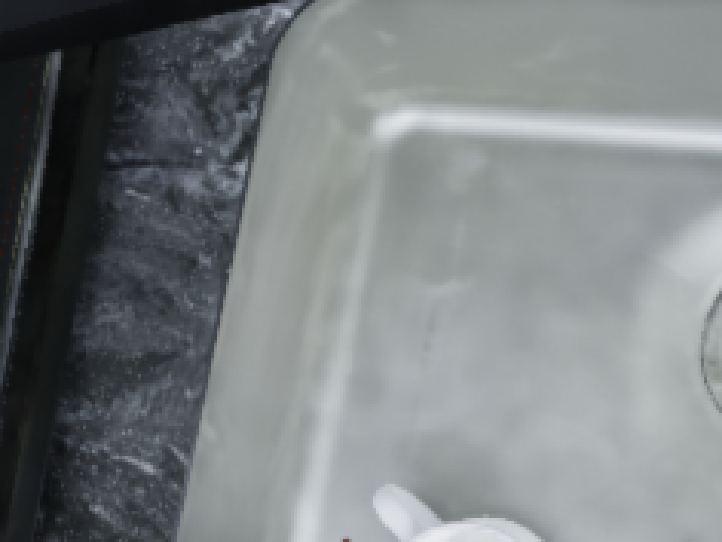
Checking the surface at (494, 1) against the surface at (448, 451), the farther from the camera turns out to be the surface at (448, 451).
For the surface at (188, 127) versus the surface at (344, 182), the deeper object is the surface at (344, 182).
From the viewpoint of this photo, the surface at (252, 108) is 18.1 inches away.
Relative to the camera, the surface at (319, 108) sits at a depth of 20.7 inches.
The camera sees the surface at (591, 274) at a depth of 21.5 inches.
